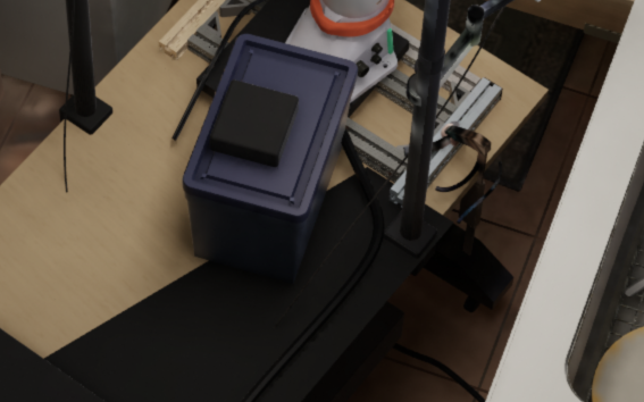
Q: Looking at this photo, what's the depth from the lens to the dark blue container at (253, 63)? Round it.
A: About 401 centimeters.
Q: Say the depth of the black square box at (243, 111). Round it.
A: About 391 centimeters.
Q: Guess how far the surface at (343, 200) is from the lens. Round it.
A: About 416 centimeters.
